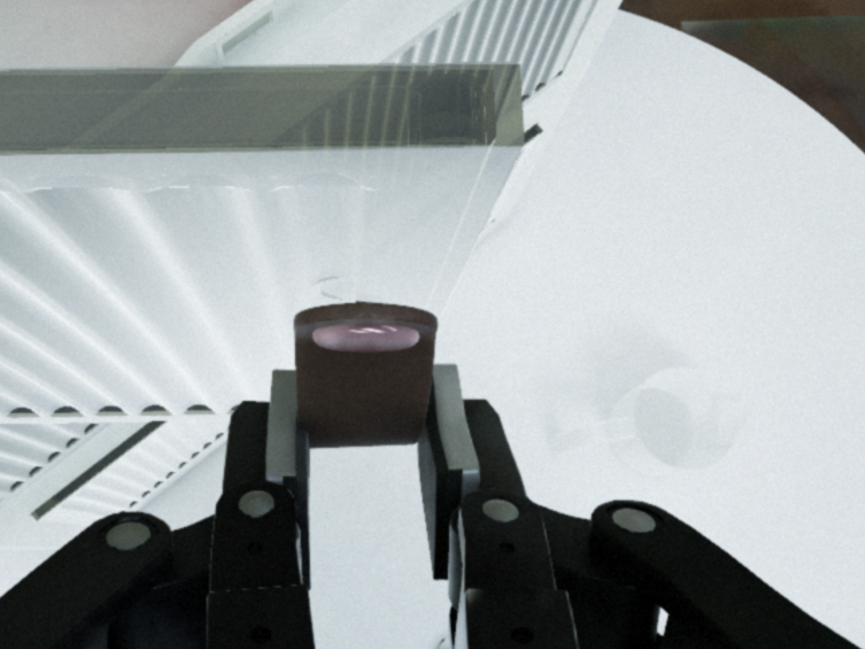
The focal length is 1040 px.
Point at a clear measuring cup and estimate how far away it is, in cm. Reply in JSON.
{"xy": [688, 415], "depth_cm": 86.1}
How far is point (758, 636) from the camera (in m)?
0.123
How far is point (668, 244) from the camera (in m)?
0.904
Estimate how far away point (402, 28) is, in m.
0.367
